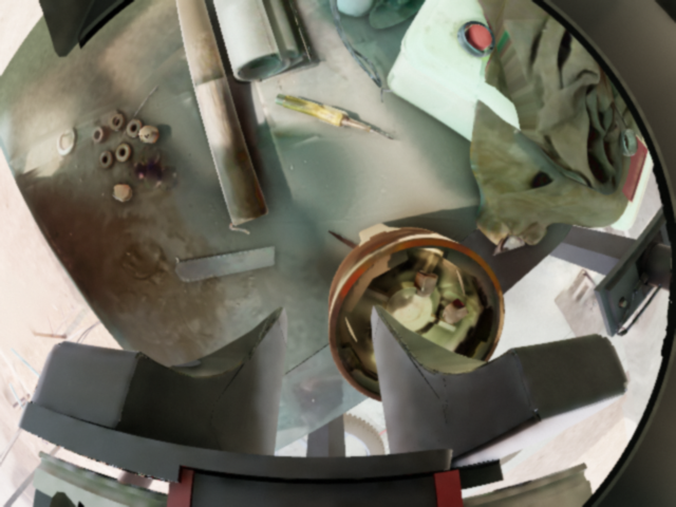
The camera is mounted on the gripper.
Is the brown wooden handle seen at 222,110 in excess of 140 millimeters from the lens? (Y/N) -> Y
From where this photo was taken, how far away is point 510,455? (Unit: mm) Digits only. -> 1318
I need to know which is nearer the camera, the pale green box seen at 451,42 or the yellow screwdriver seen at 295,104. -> pale green box
